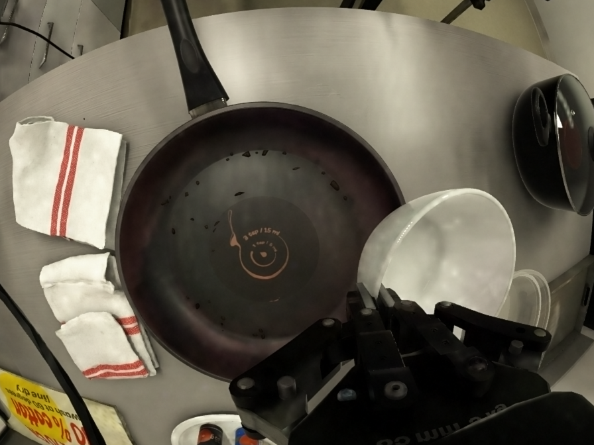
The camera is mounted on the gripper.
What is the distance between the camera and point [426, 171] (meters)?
Approximately 0.322 meters.
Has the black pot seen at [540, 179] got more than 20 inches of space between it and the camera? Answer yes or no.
No.
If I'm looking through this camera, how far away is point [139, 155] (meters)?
0.273 meters or so.
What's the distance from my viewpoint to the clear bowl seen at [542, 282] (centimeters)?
It's 30.5 centimeters away.
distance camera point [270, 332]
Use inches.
That's 12.7 inches.
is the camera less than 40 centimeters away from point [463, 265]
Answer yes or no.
Yes.
